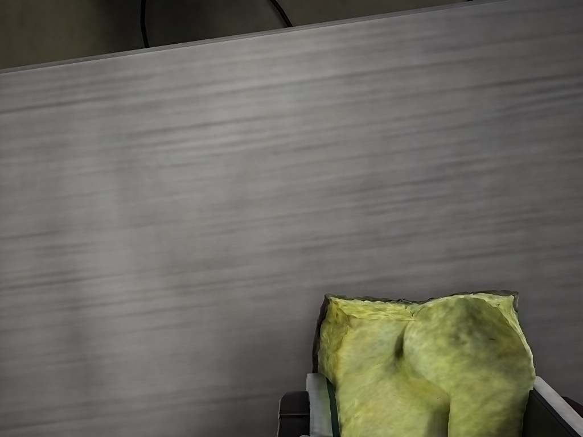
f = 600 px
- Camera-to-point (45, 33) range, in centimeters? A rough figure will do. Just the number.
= 107
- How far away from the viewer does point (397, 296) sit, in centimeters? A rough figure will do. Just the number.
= 19
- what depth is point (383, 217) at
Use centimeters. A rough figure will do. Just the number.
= 19
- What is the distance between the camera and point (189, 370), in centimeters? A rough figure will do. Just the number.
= 19
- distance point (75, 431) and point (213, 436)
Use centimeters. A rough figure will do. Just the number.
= 4
